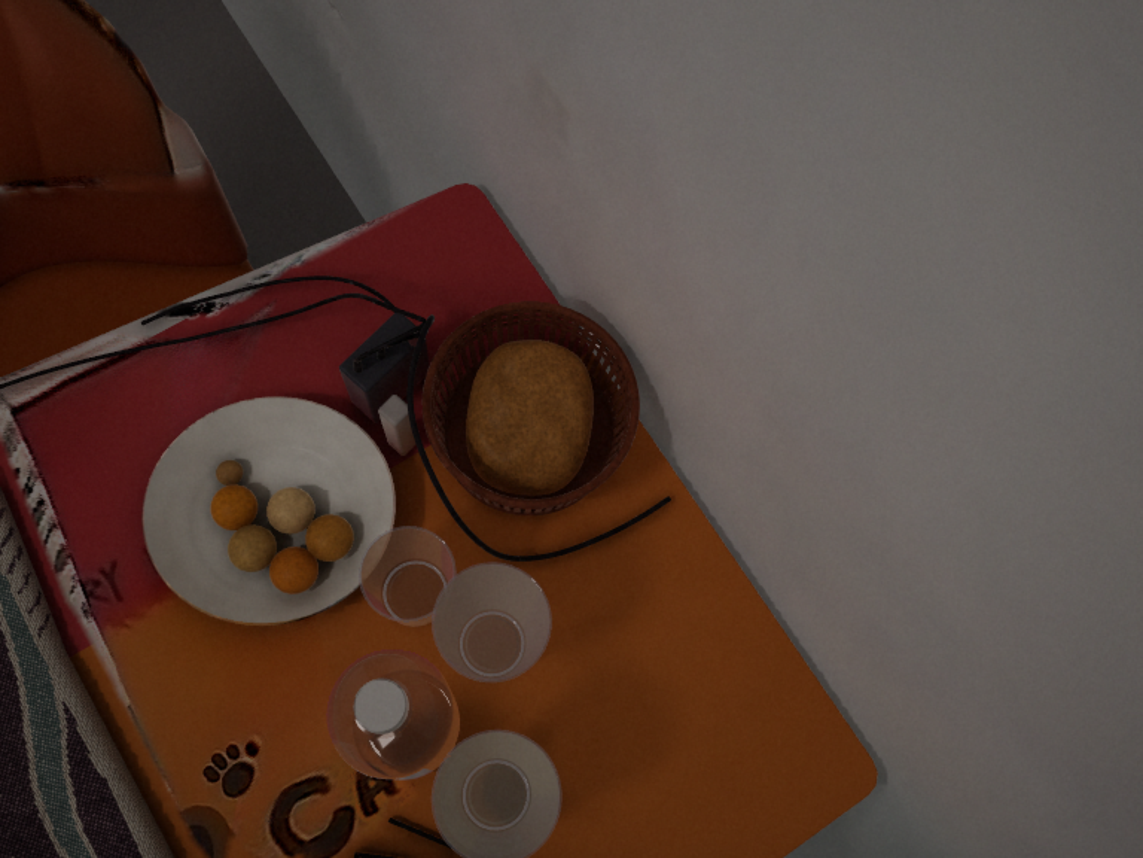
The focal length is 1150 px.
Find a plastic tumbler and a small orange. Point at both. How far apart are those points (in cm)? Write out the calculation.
Plastic tumbler: pixel (509, 605), depth ~ 91.5 cm
Small orange: pixel (296, 572), depth ~ 90.5 cm
Difference across the image ~ 17.0 cm
Depth difference = 91.5 - 90.5 = 1.0 cm
Distance = sqrt(difference across the image**2 + depth difference**2) = sqrt(17.0**2 + 1.0**2) = 17.0 cm
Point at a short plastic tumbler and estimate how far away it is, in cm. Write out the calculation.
Pixel: (424, 560)
Edges: (382, 616), (427, 530)
Size in the image = sqrt((427 - 382)**2 + (616 - 530)**2) = 97 px
Physical size ~ 7.2 cm
Distance from the camera = focal length * physical size / size in the image = 1150 * 7.2 / 97 = 85.4 cm
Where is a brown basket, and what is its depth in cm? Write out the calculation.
Pixel: (588, 475)
Edges: (459, 326), (602, 483)
Size in the image = sqrt((602 - 459)**2 + (483 - 326)**2) = 212 px
Physical size ~ 17.2 cm
Distance from the camera = focal length * physical size / size in the image = 1150 * 17.2 / 212 = 93.3 cm
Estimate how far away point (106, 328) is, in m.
1.234
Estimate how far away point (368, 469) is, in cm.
94.8
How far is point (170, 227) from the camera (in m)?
1.170
